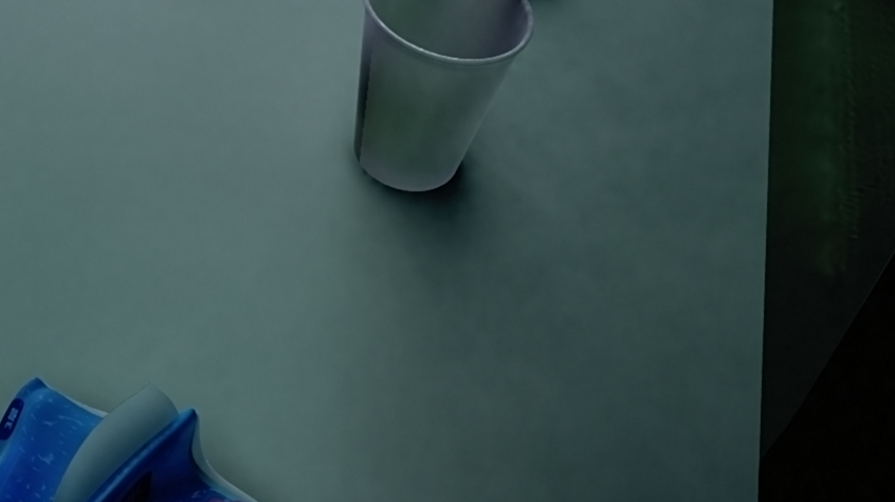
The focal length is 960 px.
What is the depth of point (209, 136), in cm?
44.7
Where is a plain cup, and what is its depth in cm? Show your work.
Position in the image: (435, 15)
Endpoints: (359, 66), (506, 74)
Size in the image = √((506 − 359)² + (74 − 66)²) = 147 px
Physical size ≈ 6.3 cm
Distance = focal length × physical size ÷ size in the image = 960 × 6.3 ÷ 147 = 41.1 cm
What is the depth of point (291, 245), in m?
0.421
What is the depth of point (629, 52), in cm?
54.9
